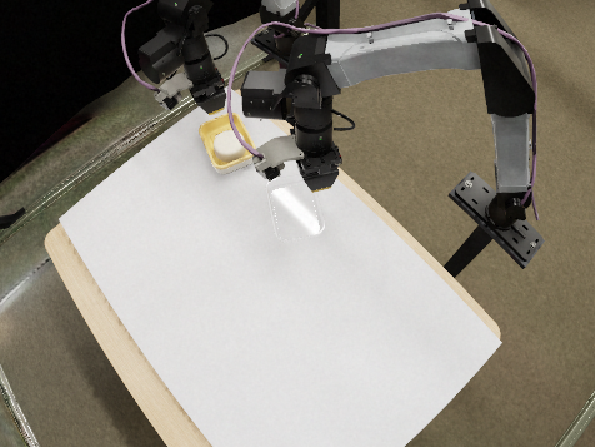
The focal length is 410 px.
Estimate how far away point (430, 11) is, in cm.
181.0
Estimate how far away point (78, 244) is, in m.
0.831
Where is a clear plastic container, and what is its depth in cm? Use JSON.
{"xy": [305, 223], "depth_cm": 77.4}
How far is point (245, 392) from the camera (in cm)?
67.0
